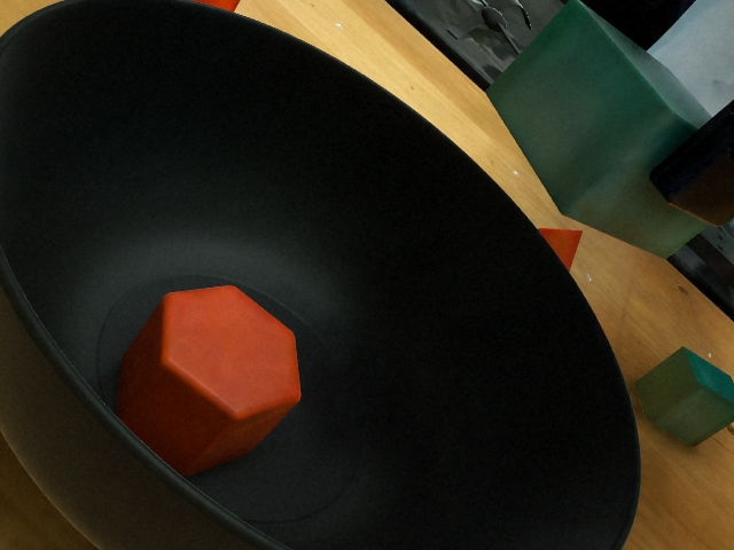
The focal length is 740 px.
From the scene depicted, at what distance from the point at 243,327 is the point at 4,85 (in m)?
0.073

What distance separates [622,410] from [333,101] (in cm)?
12.8

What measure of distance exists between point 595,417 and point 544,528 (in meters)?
0.036

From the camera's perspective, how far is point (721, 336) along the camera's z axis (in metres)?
0.491

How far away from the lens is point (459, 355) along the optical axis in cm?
24.1

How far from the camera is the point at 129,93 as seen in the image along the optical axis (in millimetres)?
202

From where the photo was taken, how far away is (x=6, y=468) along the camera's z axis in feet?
0.517

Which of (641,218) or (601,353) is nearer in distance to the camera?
(641,218)

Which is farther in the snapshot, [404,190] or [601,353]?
[404,190]

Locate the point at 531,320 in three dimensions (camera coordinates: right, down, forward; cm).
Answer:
(5.2, 1.4, 23.3)

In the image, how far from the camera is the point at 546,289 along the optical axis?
23.2 cm

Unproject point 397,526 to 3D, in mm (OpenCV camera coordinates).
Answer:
(8, 67, 198)

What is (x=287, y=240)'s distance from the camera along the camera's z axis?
249 millimetres

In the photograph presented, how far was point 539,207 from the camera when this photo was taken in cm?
44.8

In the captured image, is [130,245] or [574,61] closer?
[574,61]

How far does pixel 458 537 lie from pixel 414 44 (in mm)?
395

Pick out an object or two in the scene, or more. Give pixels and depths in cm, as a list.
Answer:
- red hexagonal block (226, 401): 16.0 cm
- green block (601, 105): 13.6 cm

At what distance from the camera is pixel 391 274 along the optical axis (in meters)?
0.254
